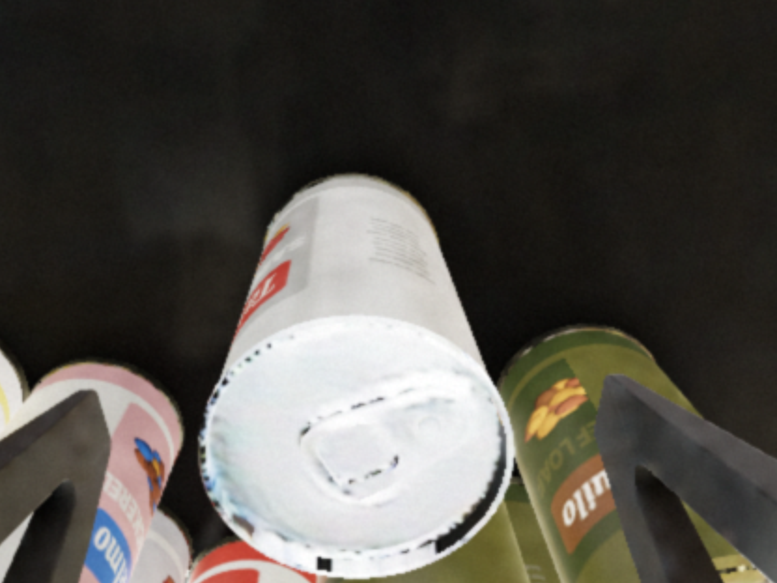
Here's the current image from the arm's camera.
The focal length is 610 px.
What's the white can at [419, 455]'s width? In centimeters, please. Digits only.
5.1
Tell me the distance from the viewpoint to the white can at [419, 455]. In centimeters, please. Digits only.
10.3
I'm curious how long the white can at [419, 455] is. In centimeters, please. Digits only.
8.1
